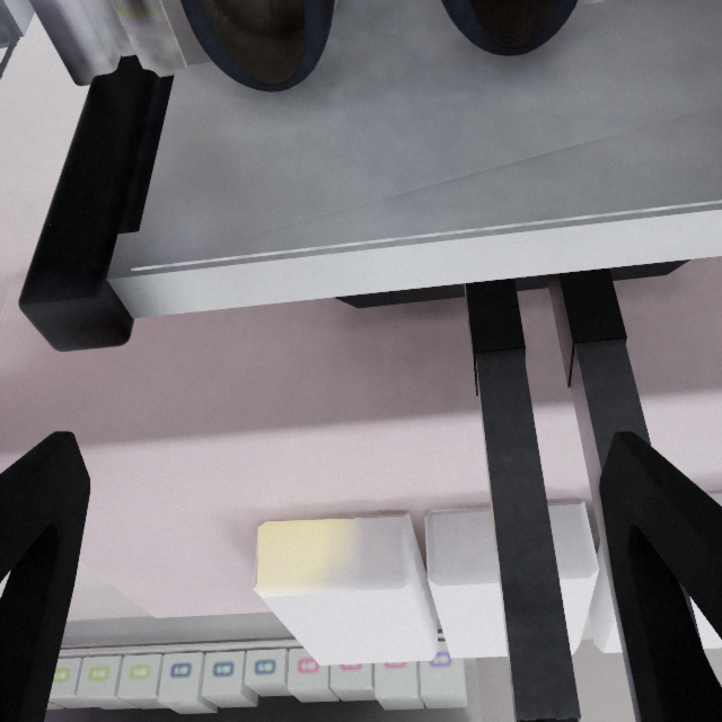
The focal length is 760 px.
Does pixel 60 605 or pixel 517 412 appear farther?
pixel 517 412

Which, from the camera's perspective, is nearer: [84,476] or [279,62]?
[84,476]

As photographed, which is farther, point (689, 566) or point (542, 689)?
point (542, 689)

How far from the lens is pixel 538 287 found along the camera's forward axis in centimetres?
119.0

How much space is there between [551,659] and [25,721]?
52.3 centimetres

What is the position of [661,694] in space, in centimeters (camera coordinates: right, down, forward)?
(4.3, 4.8, 10.9)

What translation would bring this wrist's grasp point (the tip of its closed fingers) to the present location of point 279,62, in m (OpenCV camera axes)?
(-0.034, -0.149, 0.209)

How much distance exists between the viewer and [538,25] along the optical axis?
31.1cm

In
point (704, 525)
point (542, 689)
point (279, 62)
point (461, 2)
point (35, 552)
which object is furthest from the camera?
point (542, 689)

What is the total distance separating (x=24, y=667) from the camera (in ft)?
0.362

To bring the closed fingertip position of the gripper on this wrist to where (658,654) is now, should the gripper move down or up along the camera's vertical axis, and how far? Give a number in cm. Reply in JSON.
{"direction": "down", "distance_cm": 2.7}

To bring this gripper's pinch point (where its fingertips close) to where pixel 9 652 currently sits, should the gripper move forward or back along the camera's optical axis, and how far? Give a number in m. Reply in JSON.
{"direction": "back", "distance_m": 0.018}

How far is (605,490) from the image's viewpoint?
0.425 ft

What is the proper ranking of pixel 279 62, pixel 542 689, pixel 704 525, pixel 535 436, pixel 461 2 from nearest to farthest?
pixel 704 525 → pixel 461 2 → pixel 279 62 → pixel 542 689 → pixel 535 436

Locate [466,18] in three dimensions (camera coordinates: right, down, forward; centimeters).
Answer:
(4.2, -13.5, 30.0)

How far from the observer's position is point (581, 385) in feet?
2.322

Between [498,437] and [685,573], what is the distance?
58.6 cm

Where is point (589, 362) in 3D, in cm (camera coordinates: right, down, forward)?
(21.3, 0.2, 70.7)

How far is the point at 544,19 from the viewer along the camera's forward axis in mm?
308

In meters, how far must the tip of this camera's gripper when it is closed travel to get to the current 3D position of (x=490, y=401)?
0.586

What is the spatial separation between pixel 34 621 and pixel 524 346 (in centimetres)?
64.8

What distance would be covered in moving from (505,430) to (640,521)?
0.576 metres

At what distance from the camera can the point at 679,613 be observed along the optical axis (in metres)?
0.114

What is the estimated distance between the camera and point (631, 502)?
11.7 centimetres

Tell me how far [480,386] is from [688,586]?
2.026ft

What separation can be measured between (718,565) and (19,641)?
0.097 meters

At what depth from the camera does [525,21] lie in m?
0.321
